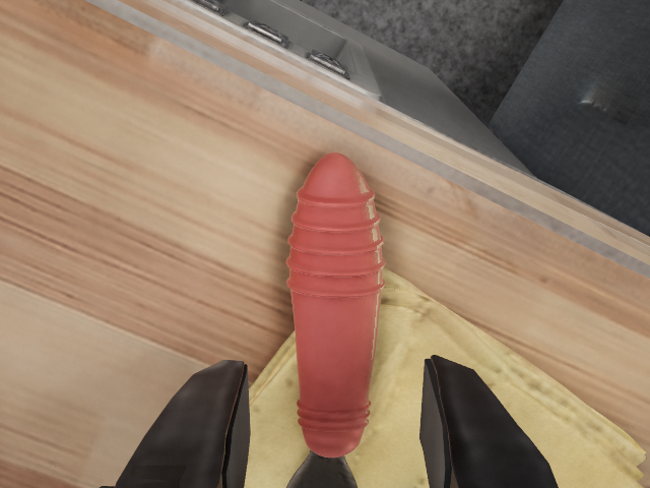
How far does the TCP still need to travel forward to reach the level of the fork?
12mm.
does the gripper's pointing line pass within 43mm of the spot at pixel column 283, row 264
A) Yes
B) No
A)
Give the along-axis distance from the fingertip plane to the spot at pixel column 283, row 264.
27mm.
